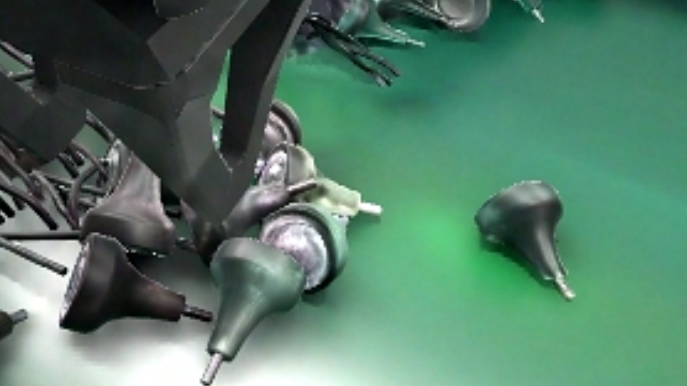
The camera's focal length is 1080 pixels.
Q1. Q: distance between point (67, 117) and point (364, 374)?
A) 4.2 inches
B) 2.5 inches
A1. A

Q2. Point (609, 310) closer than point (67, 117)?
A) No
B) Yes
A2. A

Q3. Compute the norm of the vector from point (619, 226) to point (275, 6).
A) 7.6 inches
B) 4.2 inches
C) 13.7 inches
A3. A

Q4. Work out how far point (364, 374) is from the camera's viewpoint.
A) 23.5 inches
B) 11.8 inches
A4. B

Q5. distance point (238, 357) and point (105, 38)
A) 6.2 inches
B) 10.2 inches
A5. A

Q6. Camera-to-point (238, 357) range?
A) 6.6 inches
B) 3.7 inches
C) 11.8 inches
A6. C

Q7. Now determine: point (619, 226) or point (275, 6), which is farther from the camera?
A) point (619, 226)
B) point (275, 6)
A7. A

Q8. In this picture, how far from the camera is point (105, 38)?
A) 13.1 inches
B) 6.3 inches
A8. B

